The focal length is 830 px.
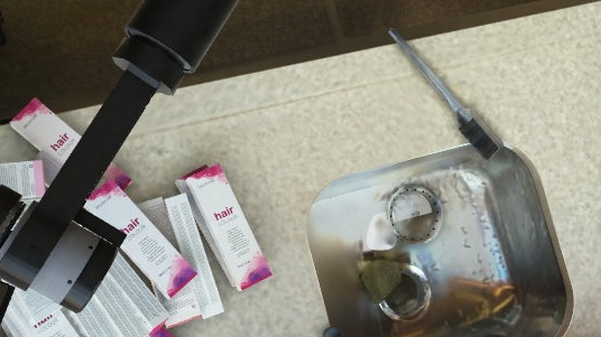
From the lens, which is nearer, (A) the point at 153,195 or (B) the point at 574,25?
(A) the point at 153,195

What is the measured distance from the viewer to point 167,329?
1.11m

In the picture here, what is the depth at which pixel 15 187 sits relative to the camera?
101.7 centimetres

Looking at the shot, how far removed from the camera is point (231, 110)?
46.13 inches

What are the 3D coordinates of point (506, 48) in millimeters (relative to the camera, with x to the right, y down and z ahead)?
(326, -190, 1292)

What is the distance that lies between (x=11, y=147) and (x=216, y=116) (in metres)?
0.27

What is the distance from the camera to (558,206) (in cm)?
127.6

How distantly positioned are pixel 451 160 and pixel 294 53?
840 mm

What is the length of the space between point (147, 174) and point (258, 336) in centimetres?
26.8

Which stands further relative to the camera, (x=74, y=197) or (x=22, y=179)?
(x=22, y=179)

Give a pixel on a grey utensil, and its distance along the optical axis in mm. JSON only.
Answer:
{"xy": [480, 142], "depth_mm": 1248}

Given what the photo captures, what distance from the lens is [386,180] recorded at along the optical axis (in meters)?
1.37

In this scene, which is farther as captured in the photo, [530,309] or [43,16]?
[43,16]

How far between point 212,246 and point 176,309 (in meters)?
0.10

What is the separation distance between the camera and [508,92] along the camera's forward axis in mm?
1282

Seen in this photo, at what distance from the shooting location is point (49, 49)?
199.1cm

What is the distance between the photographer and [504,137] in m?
1.27

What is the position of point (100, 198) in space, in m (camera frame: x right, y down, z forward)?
(-0.250, 0.038, 1.049)
